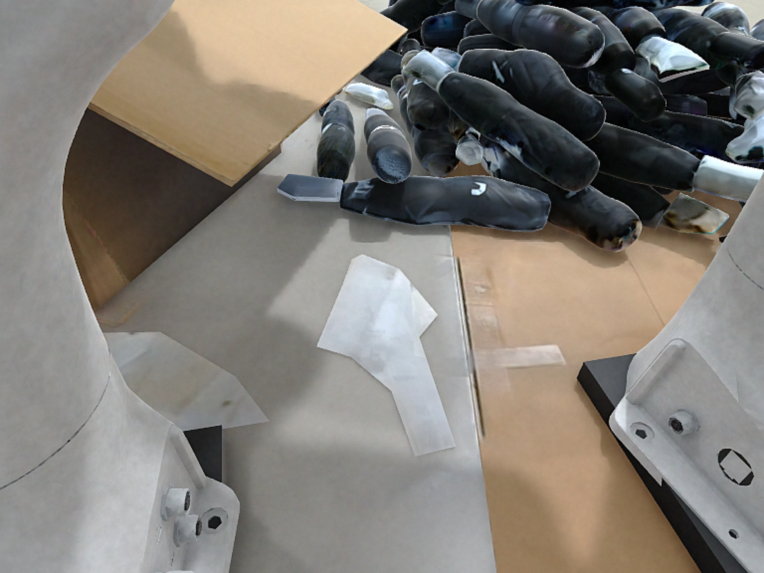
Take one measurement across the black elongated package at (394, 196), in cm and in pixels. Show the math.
Actual size ≈ 32.3 cm
Edges: (277, 190), (550, 206)
Apparent size = √((550 - 277)² + (206 - 190)²) = 273 px
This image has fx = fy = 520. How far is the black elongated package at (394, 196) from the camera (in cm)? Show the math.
Distance = focal length · actual size / apparent size = 520 · 32.3 / 273 = 61.5 cm
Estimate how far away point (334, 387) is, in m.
0.43
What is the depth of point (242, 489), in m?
0.36
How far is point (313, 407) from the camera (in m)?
0.42
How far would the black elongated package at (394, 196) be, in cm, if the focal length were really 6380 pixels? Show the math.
Distance = focal length · actual size / apparent size = 6380 · 32.3 / 273 = 754.8 cm
